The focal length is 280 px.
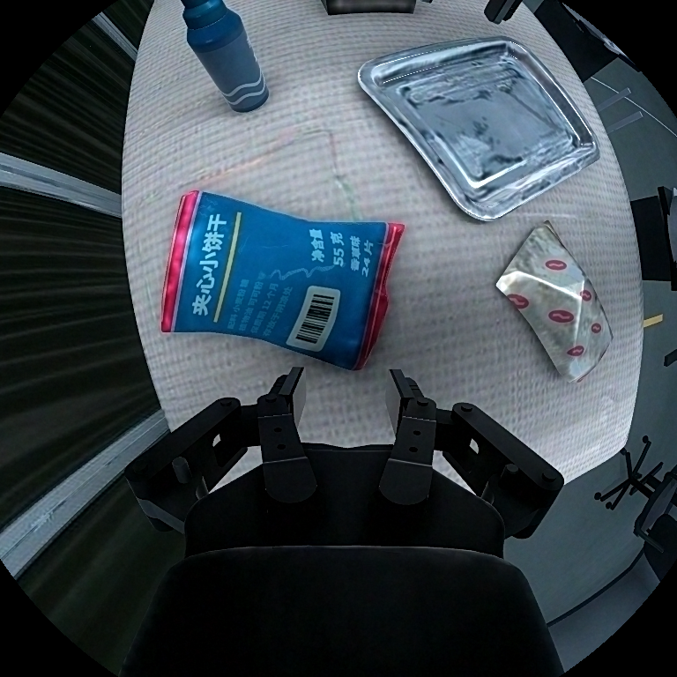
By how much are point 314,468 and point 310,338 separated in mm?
129

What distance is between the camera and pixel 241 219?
0.597 feet

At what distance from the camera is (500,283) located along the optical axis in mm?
207

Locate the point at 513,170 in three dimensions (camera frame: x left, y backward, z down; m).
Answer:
(-0.165, -0.192, -0.158)

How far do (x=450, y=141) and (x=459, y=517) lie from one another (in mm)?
266

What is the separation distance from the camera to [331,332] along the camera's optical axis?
194 millimetres

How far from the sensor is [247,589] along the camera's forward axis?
0.021 m

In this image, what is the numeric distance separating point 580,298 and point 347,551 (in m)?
0.260

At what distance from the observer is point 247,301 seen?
7.22 inches

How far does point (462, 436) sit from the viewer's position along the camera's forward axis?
102 millimetres

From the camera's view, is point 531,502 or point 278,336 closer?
point 531,502

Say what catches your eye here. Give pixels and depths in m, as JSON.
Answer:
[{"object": "silver tray", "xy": [470, 96], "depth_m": 0.178}, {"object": "food package", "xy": [530, 274], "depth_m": 0.193}, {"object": "blue snack package", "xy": [211, 279], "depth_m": 0.184}, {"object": "blue bottle", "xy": [223, 66], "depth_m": 0.119}]

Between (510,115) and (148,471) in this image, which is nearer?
(148,471)

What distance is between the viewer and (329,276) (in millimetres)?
175

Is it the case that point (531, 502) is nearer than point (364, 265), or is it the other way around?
point (531, 502)

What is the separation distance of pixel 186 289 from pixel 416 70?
29.8 cm

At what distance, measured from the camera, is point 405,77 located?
17.8 centimetres

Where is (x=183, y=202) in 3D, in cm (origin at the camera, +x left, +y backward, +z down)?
(13.0, -18.9, -11.4)
